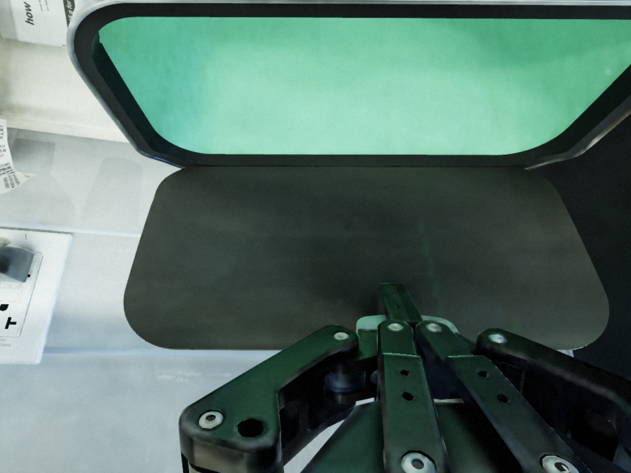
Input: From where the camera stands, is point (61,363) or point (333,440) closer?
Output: Point (333,440).
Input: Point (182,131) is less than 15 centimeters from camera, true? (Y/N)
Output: N.
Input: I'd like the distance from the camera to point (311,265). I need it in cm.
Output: Its depth is about 19.2 centimeters.
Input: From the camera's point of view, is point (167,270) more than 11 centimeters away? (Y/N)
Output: Y.
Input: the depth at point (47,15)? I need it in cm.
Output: The depth is 35.1 centimeters.
